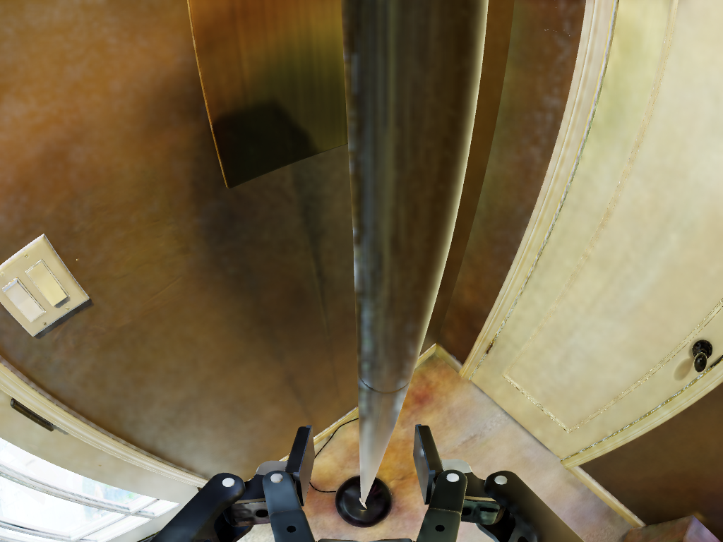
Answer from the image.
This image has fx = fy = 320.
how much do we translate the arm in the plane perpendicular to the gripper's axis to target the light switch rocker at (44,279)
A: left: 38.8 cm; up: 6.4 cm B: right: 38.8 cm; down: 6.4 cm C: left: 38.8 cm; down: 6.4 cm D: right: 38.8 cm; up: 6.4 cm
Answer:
A
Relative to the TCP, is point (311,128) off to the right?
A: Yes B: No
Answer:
B
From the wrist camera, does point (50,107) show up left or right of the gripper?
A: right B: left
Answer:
B
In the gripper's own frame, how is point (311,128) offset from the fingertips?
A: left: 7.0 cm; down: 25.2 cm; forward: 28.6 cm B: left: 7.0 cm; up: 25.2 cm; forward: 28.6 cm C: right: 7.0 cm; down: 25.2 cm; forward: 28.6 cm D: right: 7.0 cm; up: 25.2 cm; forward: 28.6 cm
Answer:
B
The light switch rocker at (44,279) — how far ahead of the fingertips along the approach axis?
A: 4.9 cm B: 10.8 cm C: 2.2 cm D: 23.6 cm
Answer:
B
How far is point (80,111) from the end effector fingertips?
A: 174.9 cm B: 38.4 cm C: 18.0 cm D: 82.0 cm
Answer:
B
